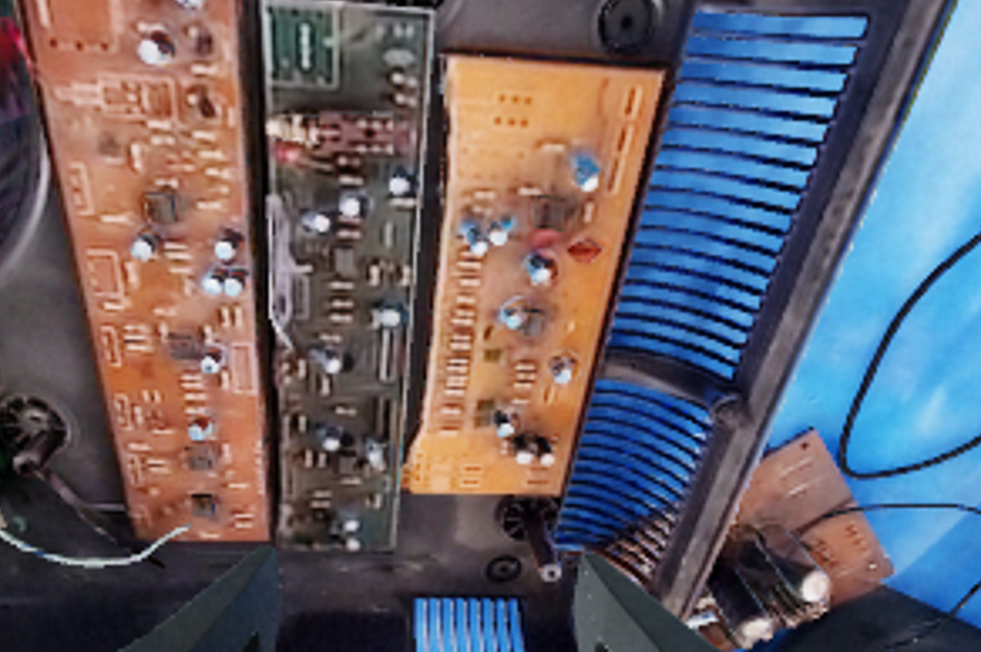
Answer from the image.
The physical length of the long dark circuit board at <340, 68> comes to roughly 19.1 centimetres.
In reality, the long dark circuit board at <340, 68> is 4.8 centimetres wide.
